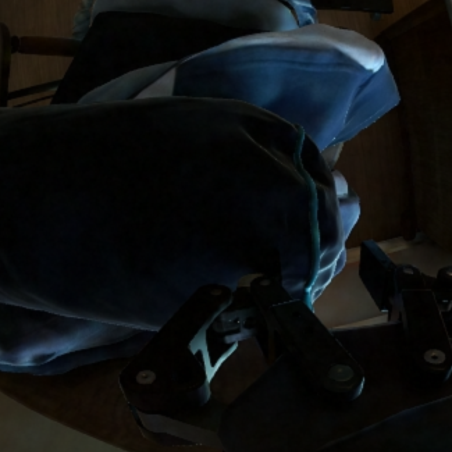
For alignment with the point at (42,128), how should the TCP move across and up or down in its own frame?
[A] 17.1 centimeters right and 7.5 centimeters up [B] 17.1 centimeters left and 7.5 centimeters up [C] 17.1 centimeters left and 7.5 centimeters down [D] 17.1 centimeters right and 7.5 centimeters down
B
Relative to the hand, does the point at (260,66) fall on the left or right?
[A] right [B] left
B
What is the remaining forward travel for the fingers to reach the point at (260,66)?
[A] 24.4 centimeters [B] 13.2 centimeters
B
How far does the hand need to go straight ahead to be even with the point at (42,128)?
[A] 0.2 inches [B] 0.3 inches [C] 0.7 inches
C
